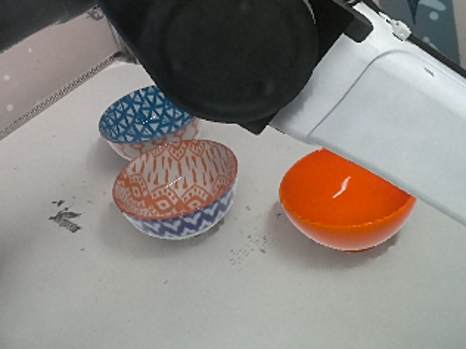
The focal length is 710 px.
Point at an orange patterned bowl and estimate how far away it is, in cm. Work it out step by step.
Position in the image: (204, 177)
Endpoints: (112, 189), (235, 189)
Apparent size = 235 - 112 = 123 px
Actual size ≈ 11.4 cm
Distance = focal length · actual size / apparent size = 710 · 11.4 / 123 = 65.8 cm
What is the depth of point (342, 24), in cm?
26.2
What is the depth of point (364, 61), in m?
0.27
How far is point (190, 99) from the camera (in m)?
0.26
